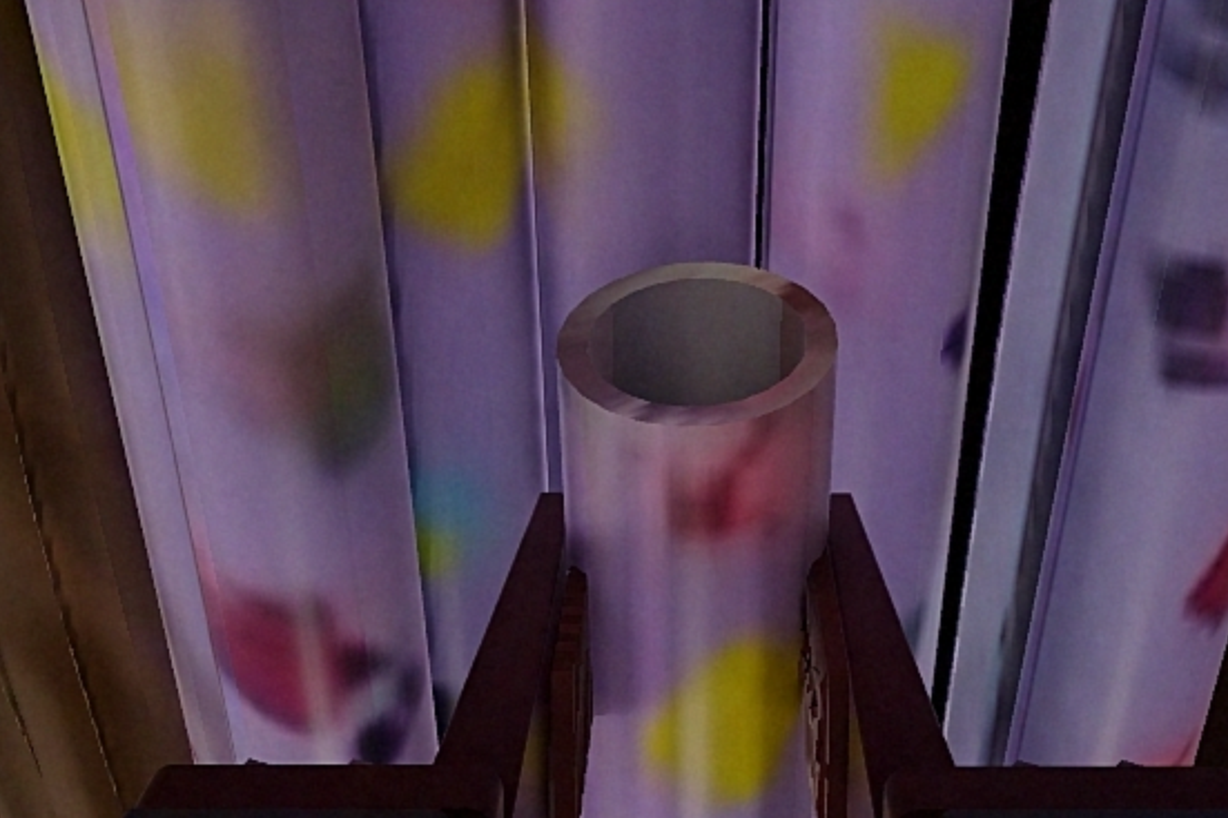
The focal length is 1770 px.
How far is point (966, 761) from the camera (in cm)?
29.2
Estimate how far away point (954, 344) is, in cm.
22.9
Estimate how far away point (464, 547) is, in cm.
24.4
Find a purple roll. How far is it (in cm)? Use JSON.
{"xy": [281, 417], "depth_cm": 20.1}
